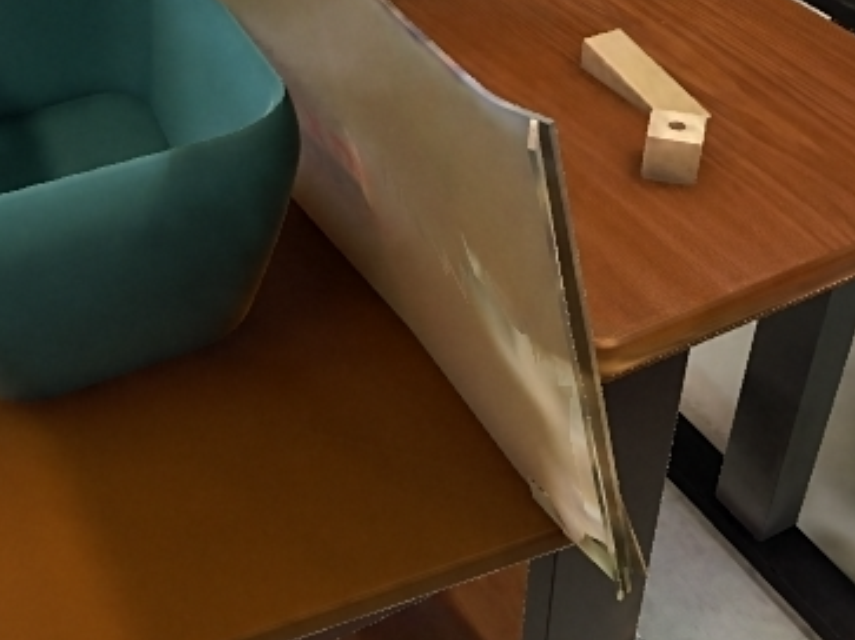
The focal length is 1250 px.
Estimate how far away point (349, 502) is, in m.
0.678
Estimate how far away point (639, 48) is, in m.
0.770
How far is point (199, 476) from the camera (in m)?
0.689
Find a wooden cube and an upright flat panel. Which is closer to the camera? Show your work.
Wooden cube: pixel (681, 158), depth ≈ 67.1 cm
Upright flat panel: pixel (441, 151), depth ≈ 52.4 cm
Depths: 52.4 < 67.1
Closer to the camera: upright flat panel
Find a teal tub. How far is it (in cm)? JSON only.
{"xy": [123, 234], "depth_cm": 63.6}
